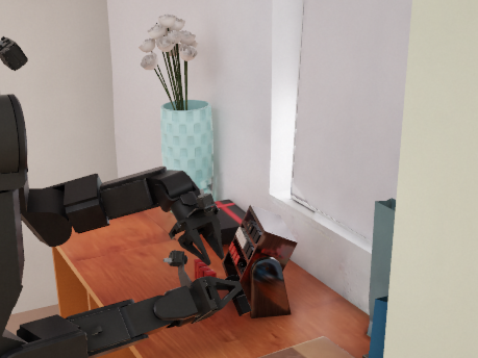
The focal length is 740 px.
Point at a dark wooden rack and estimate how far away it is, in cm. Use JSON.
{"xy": [256, 274], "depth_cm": 157.3}
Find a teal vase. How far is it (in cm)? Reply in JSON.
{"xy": [196, 147], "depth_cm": 211.3}
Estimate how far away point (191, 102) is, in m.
2.197
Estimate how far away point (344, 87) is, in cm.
160.1
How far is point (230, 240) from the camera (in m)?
1.979
